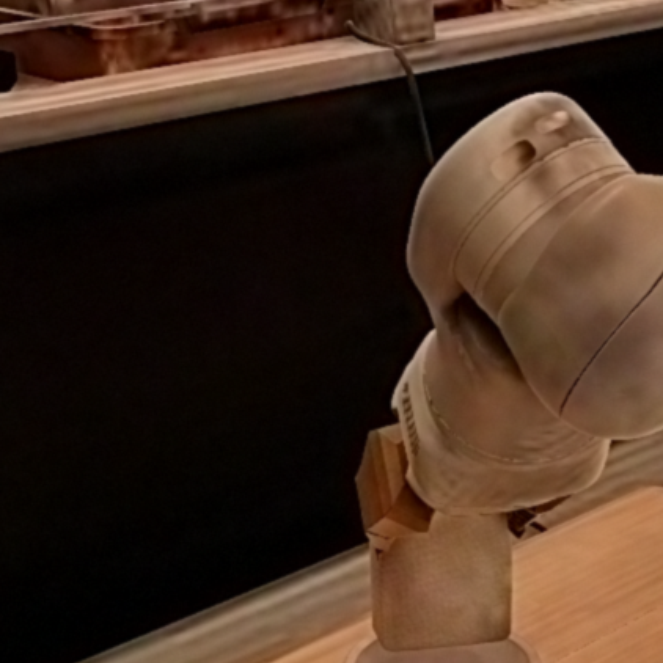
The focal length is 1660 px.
When you look at this photo, can you tell me which of the two, pixel (497,113) or pixel (453,445), is positioned farther away from the camera that took it? Tell me briefly.
=> Pixel (453,445) is further away.
Pixel (462,461) and pixel (497,113): distance? Tell me briefly.
=> Close to 169 mm.
Give the depth of pixel (564,195) relative to the camera. Tell me briefly.
=> 571 mm or so.
